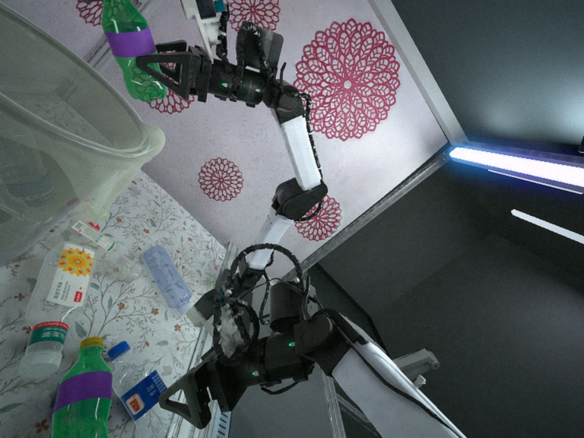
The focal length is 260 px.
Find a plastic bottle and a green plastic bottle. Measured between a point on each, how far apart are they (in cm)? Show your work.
Plastic bottle: at (54, 311), depth ≈ 37.5 cm
Green plastic bottle: at (122, 39), depth ≈ 36.7 cm
Offset across the image ≈ 39.6 cm
Depth offset = 37.5 - 36.7 = 0.8 cm
Distance = sqrt(offset across the image^2 + depth offset^2) = sqrt(39.6^2 + 0.8^2) = 39.6 cm
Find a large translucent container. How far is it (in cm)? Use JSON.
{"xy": [90, 111], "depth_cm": 46.2}
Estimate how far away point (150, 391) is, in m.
0.407
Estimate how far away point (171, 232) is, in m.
0.822
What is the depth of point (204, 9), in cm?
39.1
